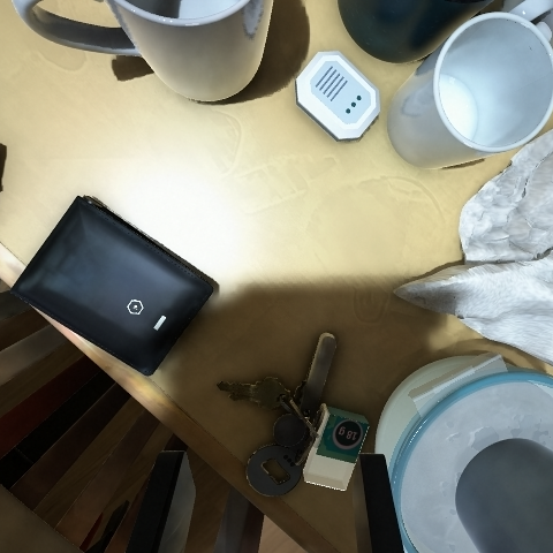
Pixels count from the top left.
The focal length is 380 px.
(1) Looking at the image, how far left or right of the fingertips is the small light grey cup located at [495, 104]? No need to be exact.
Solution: Right: 15 cm.
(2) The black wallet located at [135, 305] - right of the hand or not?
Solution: No.
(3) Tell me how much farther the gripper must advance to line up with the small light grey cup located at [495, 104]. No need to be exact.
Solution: 24 cm.
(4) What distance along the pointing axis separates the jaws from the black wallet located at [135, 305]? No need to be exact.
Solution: 16 cm.
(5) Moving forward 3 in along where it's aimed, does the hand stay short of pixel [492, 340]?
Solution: Yes.
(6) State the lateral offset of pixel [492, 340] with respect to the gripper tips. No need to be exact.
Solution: Right: 18 cm.
